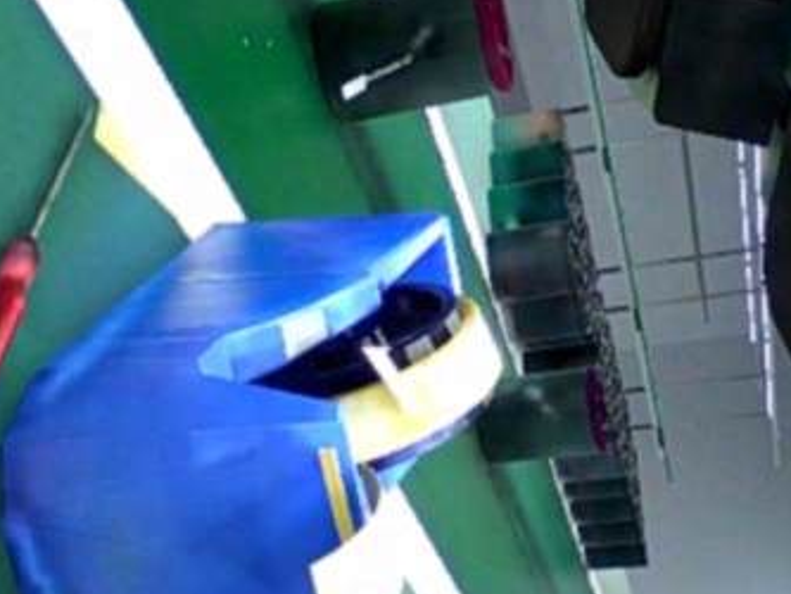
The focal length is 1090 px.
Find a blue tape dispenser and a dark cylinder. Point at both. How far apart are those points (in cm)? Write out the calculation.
Blue tape dispenser: pixel (105, 481), depth ≈ 26.8 cm
Dark cylinder: pixel (511, 250), depth ≈ 113.7 cm
Difference across the image ≈ 27.2 cm
Depth difference = 113.7 − 26.8 = 86.9 cm
Straight-line distance = √(difference across the image² + depth difference²) = √(27.2² + 86.9²) = 91.1 cm
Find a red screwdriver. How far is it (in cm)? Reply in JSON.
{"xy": [13, 272], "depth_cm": 27.9}
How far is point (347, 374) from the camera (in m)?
0.315
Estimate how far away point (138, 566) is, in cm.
27.0
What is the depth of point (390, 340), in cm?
35.1
